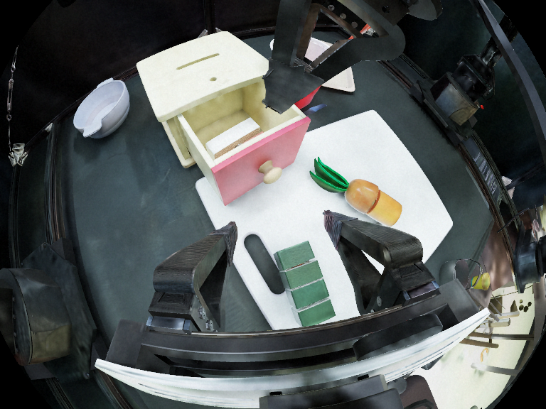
The orange toy carrot at <357, 198>: how much farther than the green block at <306, 275>?
=> About 41 mm.
The spot at pixel <364, 163>: how much farther than the spot at pixel <152, 187>?
=> About 42 mm.
The spot at pixel <429, 35>: how much farther than the spot at pixel <272, 66>?
=> About 283 mm.
The spot at pixel <472, 98>: how much farther than the spot at pixel <168, 85>?
=> About 97 mm.
distance camera the two-handled container at <104, 121>
=> About 239 mm.
Using depth, how far is the two-handled container at <104, 121> from the green block at <306, 275>?
=> About 373 mm.
The spot at pixel <322, 231> — depth?
=> About 257 mm.
The spot at pixel <322, 231> to the orange toy carrot at <357, 198>, how far?
=> About 61 mm.
